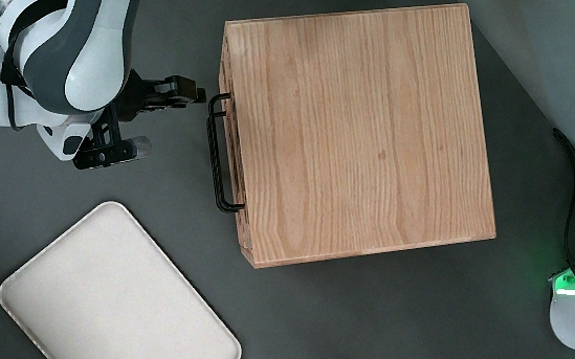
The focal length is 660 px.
The wooden drawer cabinet seen at 363,162 is how far from the camera? Approx. 909 millimetres.
How far off is the wooden drawer cabinet seen at 363,162 from the black cable seen at 564,138? Approx. 611 millimetres.
What's the distance from my viewpoint to the off-white tray seen at 149,336? Approx. 1181 millimetres.
Do you think the spot at pixel 470,107 or the spot at pixel 81,298 is closer to the camera? The spot at pixel 470,107.
Would you say the spot at pixel 171,196 lies more than 2000 millimetres from where the camera is? (Y/N) N.
Distance from camera to the black cable seen at 564,138: does it exceed 2000 millimetres? (Y/N) N.
Please report the distance between the lens and the spot at pixel 44,312. Approx. 1153 millimetres.
